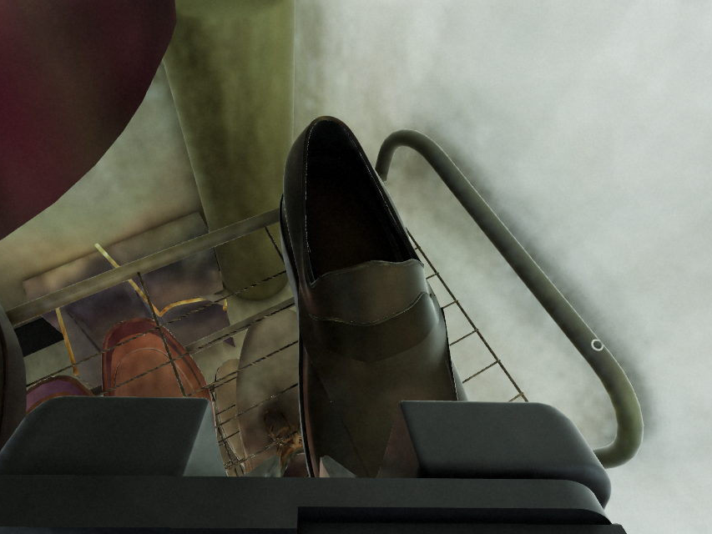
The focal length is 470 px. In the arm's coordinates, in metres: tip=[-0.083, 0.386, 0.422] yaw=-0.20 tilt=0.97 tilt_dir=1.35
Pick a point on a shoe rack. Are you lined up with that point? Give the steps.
Shoe rack: at (603, 359)
Spot straight below the gripper: (289, 499)
Offset right in the picture ≈ 0.179 m
Offset up in the picture ≈ 0.068 m
Picture right, in the arm's axes = (cos(yaw), sin(yaw)) = (cos(-0.20), sin(-0.20)) = (0.980, -0.199)
Picture up, in the arm's axes = (-sin(yaw), cos(yaw)) = (0.199, 0.980)
Move = offset right × picture right + offset up × picture up = 0.179 × (0.980, -0.199) + 0.068 × (0.199, 0.980) = (0.189, 0.031) m
New position = tip + move = (-0.083, 0.386) + (0.189, 0.031) = (0.106, 0.417) m
Length of the move = √(0.189² + 0.031²) = 0.192 m
Lined up (within 0.02 m)? 0.192 ≥ 0.02, so no
